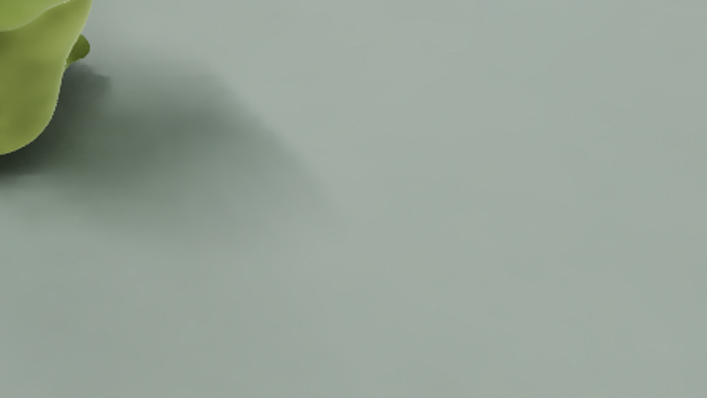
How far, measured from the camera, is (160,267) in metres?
0.57

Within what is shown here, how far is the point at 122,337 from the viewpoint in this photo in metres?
0.55

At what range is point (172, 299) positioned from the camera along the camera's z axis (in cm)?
56.2

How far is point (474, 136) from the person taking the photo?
60.2cm

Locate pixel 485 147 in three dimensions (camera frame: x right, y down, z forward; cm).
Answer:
(2.7, -1.1, 59.9)

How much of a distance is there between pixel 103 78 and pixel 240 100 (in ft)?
0.10

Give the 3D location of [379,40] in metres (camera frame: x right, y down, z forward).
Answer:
(0.006, -0.034, 0.624)

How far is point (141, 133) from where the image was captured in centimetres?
59.7

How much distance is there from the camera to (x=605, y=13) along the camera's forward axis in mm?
634

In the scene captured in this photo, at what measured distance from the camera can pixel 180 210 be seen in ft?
1.90

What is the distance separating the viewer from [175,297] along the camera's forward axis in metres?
0.56

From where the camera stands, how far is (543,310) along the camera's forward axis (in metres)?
0.56

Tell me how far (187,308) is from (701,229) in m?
0.11

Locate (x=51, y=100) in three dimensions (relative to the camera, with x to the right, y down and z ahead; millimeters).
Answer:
(-61, -20, 580)

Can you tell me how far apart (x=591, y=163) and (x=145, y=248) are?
95 mm
